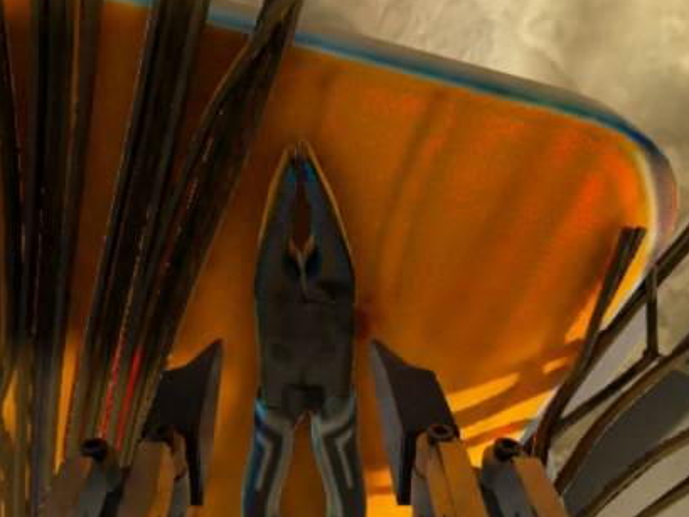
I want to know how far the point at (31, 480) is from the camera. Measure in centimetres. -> Approximately 23.5 centimetres.
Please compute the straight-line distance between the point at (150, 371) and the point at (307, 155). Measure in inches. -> I get 3.9 inches.
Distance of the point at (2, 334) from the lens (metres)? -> 0.192 metres or so.
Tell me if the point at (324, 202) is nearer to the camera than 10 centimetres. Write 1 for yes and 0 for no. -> 0
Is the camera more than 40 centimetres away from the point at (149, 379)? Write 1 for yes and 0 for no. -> 0
